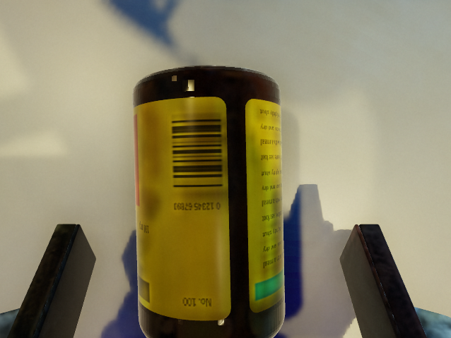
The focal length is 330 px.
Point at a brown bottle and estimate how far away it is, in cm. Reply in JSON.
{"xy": [205, 178], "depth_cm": 8.9}
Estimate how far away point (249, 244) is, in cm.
9.3
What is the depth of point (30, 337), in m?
0.079
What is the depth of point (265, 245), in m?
0.096
